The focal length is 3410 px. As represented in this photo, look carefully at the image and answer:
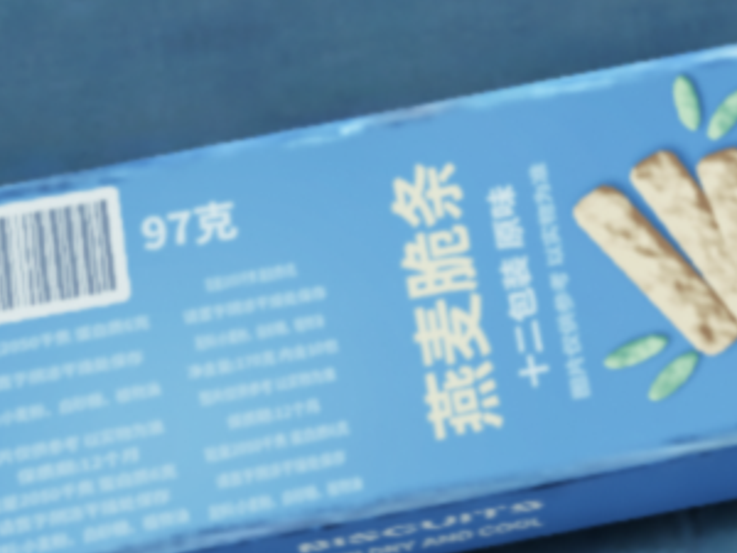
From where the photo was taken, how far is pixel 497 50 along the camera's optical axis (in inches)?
33.51

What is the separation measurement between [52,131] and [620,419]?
171 millimetres

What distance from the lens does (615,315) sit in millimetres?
782

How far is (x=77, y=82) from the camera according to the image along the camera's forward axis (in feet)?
2.81

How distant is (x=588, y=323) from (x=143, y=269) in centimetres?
10.4

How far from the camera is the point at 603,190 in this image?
79.4 centimetres

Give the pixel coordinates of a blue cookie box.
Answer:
(305, 436)

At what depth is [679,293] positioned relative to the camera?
78.3 centimetres

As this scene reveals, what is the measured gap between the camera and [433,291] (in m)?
0.79

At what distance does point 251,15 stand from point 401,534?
0.15m

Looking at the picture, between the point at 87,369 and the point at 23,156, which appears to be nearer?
the point at 87,369

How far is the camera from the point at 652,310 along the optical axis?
2.564 ft

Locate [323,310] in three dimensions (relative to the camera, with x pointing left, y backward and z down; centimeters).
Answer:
(1.0, -78.8, 0.8)

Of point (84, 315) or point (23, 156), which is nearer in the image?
point (84, 315)

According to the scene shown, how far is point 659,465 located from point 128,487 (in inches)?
4.73

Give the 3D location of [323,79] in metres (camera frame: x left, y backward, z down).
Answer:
(0.011, -0.852, -0.049)

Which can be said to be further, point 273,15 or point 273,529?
point 273,15

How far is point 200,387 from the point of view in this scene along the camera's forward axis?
78.3cm
